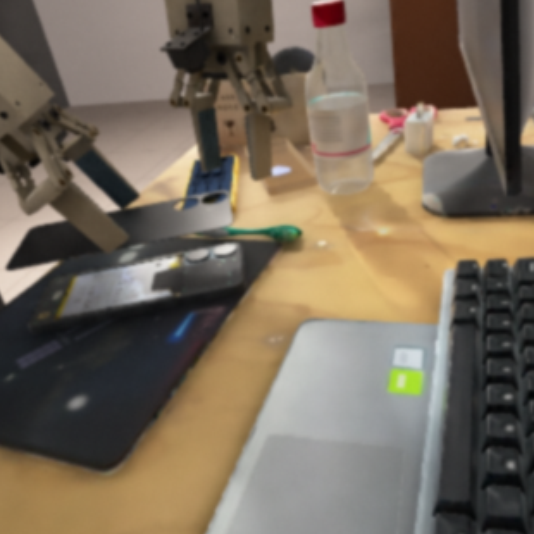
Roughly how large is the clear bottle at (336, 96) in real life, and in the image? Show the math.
Physical span ~ 17.0 cm
Endpoints: (329, 26), (346, 194)
Apparent span = sqrt((346 - 329)**2 + (194 - 26)**2) = 169 px
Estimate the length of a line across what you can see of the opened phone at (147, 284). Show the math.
Physical span ~ 17.3 cm
Endpoints: (36, 307), (242, 265)
Apparent span = sqrt((242 - 36)**2 + (307 - 265)**2) = 210 px
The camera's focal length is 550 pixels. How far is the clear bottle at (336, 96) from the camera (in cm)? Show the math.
Depth = focal length * physical span / apparent span = 550 * 17.0 / 169 = 55.3 cm
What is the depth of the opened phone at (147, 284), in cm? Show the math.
Depth = focal length * physical span / apparent span = 550 * 17.3 / 210 = 45.3 cm
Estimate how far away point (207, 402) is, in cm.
35.0
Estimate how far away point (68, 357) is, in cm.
40.2
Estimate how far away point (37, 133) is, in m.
0.372
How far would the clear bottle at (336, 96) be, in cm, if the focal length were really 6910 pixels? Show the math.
Depth = focal length * physical span / apparent span = 6910 * 17.0 / 169 = 695.1 cm
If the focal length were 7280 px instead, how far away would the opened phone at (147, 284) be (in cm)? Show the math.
Depth = focal length * physical span / apparent span = 7280 * 17.3 / 210 = 599.7 cm
